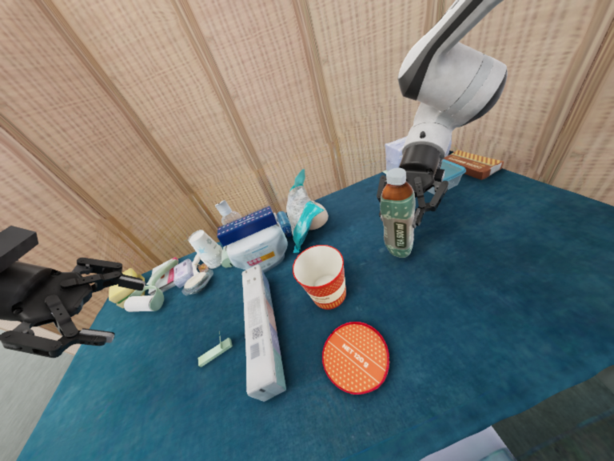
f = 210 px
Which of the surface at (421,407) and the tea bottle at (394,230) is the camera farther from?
The tea bottle at (394,230).
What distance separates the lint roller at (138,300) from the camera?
63.0 cm.
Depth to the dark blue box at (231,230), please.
54.8 cm.
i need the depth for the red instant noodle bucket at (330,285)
40.5 cm.
